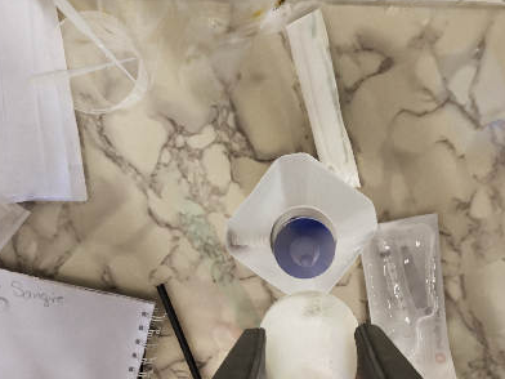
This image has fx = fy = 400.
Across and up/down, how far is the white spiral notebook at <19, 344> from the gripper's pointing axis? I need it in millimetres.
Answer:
left 239 mm; down 191 mm
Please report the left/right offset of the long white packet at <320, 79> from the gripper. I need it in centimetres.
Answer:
right 1.9 cm
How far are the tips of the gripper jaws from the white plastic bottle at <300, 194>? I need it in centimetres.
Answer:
8.6 cm
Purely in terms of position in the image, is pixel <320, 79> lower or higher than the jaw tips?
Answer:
higher
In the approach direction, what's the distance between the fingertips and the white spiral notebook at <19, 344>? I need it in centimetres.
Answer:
18.1 cm
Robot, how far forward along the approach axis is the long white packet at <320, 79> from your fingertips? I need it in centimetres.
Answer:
27.3 cm
